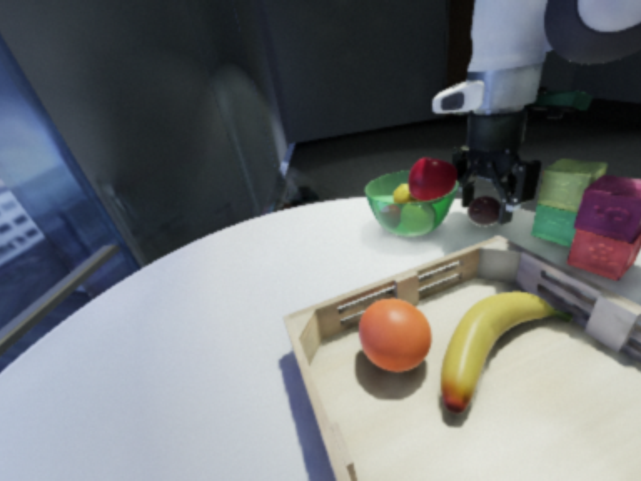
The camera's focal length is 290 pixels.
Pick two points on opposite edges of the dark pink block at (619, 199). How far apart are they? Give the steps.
Physical size ≈ 7.5 cm
Edge pixels: (611, 236), (625, 177)
Size in the image = √((625 − 611)² + (236 − 177)²) = 61 px
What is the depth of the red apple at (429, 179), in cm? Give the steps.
Physical size ≈ 7.1 cm
Edge pixels: (409, 174), (453, 185)
Size in the image = √((453 − 409)² + (185 − 174)²) = 45 px
Depth = focal length × physical size ÷ size in the image = 290 × 7.1 ÷ 45 = 45.8 cm
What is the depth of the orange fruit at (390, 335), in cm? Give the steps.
Physical size ≈ 6.8 cm
Edge pixels: (359, 335), (432, 335)
Size in the image = 432 − 359 = 73 px
Depth = focal length × physical size ÷ size in the image = 290 × 6.8 ÷ 73 = 27.0 cm
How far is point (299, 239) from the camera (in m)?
0.574
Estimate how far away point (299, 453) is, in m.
0.252
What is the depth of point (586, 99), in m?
0.392
